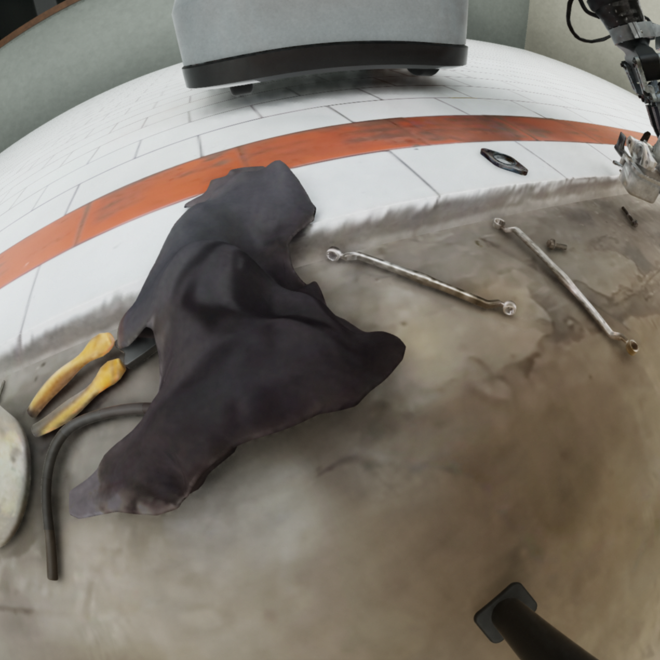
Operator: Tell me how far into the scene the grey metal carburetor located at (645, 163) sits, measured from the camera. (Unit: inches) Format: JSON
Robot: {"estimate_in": 8.9}
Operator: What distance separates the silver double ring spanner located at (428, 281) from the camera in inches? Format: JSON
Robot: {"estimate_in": 10.1}
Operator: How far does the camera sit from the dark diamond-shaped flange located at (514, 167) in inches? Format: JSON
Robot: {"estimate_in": 11.9}
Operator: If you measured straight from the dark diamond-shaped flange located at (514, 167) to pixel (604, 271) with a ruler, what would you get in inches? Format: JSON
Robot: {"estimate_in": 6.0}
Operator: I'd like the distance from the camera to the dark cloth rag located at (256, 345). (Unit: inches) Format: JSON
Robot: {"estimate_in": 5.8}
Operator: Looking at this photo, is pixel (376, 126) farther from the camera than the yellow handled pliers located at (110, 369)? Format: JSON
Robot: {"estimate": true}
